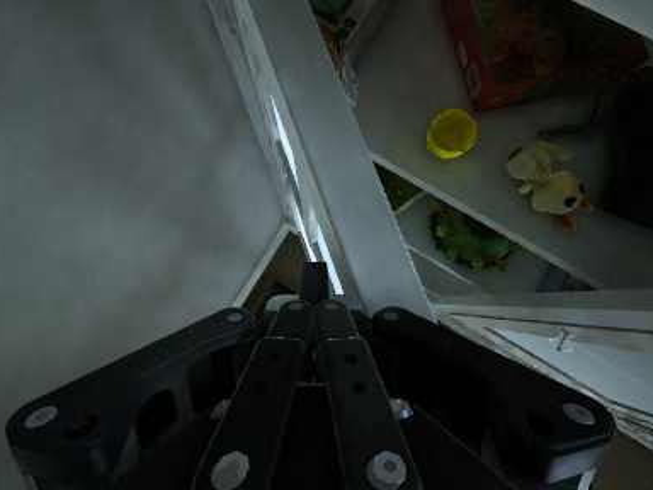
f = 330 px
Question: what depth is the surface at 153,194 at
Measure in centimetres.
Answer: 36.0 centimetres

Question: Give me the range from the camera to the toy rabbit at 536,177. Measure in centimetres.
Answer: 39.3 centimetres

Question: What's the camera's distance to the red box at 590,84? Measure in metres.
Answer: 0.438 metres

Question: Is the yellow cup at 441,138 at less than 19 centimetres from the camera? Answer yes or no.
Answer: no

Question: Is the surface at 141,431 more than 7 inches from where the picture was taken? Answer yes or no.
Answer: no

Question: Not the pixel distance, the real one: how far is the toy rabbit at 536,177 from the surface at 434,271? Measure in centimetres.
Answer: 62.8 centimetres

